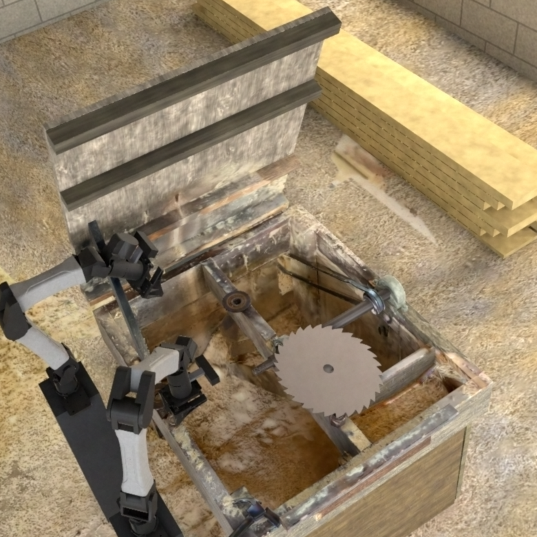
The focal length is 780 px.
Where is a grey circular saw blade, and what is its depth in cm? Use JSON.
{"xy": [308, 354], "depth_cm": 220.4}
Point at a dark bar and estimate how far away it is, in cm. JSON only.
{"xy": [123, 308], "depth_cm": 223.5}
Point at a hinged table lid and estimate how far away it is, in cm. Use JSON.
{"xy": [191, 190], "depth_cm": 232.7}
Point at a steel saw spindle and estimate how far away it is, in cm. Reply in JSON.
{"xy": [339, 322], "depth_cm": 230.4}
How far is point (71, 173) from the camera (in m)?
1.900
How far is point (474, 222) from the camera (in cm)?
340.2
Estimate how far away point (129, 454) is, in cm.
180.9
